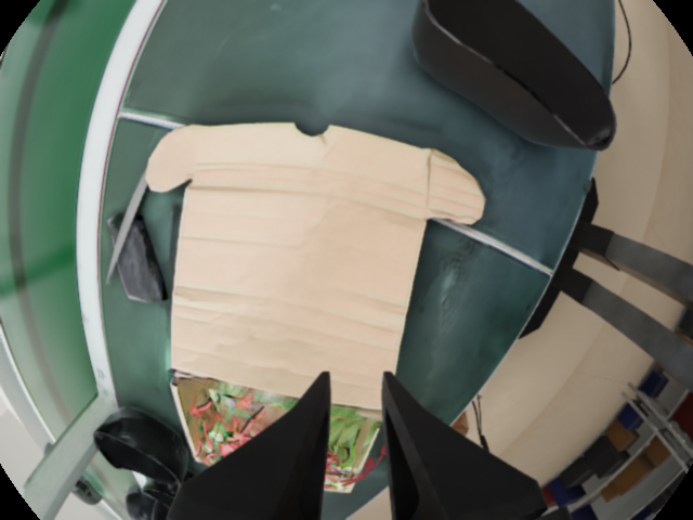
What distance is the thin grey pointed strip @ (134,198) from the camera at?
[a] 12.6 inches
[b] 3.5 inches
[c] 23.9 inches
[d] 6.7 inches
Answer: [d]
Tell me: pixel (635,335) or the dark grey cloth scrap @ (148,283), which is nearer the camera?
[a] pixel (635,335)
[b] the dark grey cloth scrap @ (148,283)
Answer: [b]
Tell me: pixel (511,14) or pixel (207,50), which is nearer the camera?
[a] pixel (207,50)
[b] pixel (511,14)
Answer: [b]
